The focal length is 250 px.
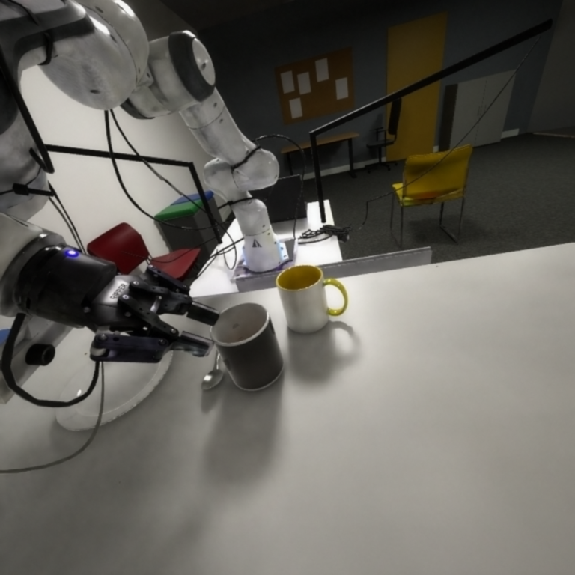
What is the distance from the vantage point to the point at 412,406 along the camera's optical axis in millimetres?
312

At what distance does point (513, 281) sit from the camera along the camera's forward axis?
0.453m

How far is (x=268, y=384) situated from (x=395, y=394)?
0.577 ft

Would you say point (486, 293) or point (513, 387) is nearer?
point (513, 387)

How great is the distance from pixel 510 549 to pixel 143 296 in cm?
40.4

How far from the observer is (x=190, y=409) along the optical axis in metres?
0.373

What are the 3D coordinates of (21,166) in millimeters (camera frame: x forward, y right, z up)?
(239, -253, 115)

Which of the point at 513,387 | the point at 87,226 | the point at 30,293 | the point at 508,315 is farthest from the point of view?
the point at 87,226

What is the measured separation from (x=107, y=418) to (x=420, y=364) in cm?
45.8

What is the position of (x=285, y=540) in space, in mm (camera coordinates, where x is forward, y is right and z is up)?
(236, -2, -237)

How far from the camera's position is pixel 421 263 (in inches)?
29.53

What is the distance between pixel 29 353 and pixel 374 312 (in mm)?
466

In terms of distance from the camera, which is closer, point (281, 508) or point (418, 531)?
point (418, 531)

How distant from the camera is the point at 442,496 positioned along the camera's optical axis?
0.783 feet

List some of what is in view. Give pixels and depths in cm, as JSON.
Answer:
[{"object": "silver spoon", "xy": [210, 383], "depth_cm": 39.6}, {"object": "dark mug", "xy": [244, 350], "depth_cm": 32.7}, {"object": "white mug", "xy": [308, 295], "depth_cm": 40.7}]

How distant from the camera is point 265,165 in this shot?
736mm

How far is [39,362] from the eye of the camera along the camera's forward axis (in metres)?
0.252

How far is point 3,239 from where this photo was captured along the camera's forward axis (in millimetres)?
183
